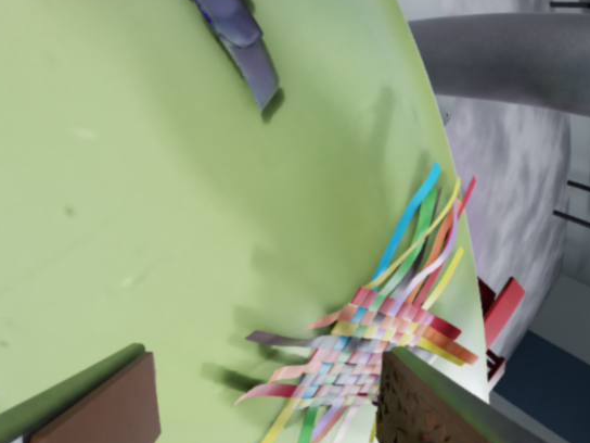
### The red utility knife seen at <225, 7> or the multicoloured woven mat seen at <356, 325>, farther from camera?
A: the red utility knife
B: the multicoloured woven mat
B

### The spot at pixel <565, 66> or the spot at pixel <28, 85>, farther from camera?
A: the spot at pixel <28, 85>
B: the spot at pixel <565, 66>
B

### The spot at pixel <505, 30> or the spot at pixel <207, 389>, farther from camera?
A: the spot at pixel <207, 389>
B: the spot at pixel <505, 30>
B

